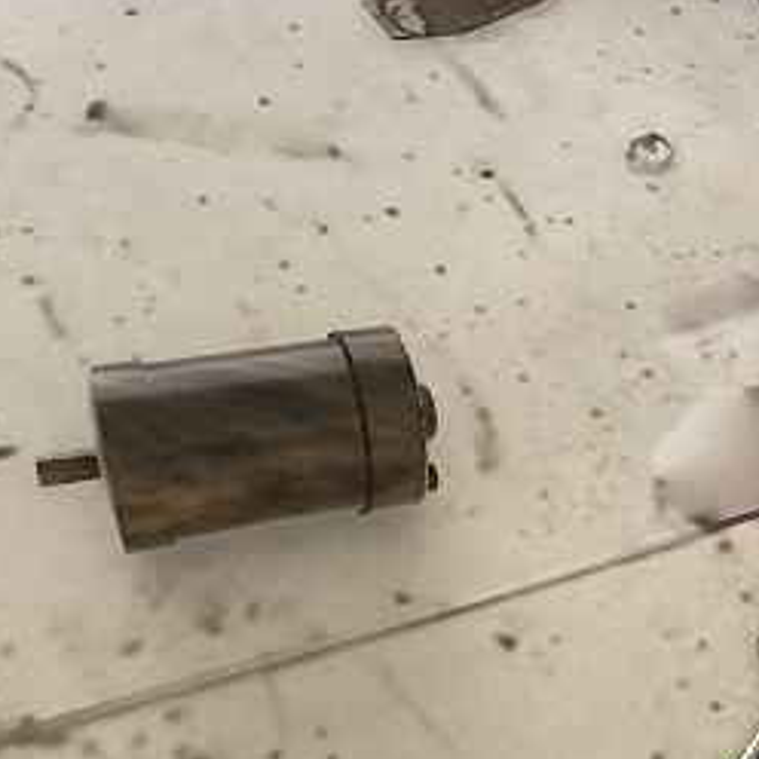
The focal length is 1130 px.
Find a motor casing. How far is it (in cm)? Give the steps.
Location: (322, 429)
Endpoints: (37, 470), (437, 413)
Apparent size = √((437 − 37)² + (470 − 413)²) = 404 px
Physical size ≈ 10.5 cm
Depth = focal length × physical size ÷ apparent size = 1130 × 10.5 ÷ 404 = 29.4 cm
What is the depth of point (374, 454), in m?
0.301
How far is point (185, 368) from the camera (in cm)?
29.6
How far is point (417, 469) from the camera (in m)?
0.308
